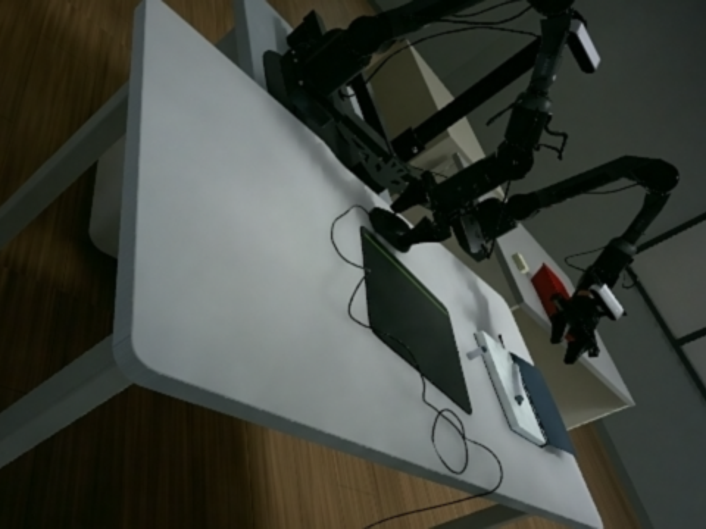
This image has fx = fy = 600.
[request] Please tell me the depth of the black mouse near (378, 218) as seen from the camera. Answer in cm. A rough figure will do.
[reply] 106
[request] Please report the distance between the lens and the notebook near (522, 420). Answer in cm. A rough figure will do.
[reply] 114
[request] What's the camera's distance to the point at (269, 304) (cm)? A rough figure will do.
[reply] 65
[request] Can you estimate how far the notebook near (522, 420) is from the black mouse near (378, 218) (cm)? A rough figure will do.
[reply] 47
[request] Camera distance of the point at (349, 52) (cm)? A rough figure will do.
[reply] 99
